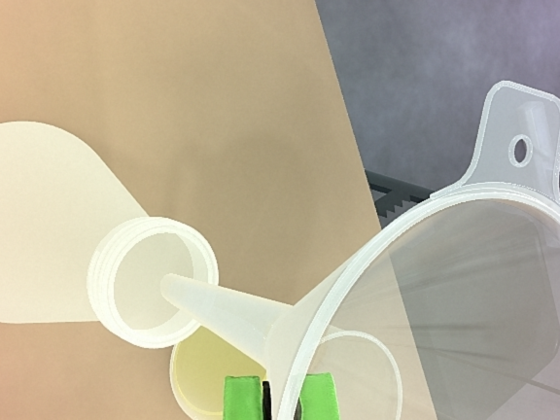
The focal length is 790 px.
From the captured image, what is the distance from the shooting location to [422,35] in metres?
1.780

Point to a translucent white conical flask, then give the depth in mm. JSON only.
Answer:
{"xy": [28, 262], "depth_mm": 307}

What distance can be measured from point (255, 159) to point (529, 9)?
1679 millimetres

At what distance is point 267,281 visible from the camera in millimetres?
512

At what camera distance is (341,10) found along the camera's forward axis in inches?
64.60

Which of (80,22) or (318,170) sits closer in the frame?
(80,22)

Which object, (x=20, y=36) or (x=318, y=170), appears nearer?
(x=20, y=36)

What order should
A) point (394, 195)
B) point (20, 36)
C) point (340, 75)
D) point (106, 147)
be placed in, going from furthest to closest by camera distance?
point (340, 75) → point (394, 195) → point (106, 147) → point (20, 36)

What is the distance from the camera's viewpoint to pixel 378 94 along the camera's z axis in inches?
68.01

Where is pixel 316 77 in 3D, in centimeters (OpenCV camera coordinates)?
(2.4, -8.7, 51.4)

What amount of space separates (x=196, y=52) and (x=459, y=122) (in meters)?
1.504

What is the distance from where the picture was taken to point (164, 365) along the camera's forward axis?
475 millimetres

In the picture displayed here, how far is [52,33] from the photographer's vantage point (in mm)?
410

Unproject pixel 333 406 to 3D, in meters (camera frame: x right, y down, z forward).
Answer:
(0.010, 0.036, 0.146)

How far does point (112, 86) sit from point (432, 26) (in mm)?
1471

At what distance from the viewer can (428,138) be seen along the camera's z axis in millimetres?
1830

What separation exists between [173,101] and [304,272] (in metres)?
0.150

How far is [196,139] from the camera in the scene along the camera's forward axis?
46.8 cm
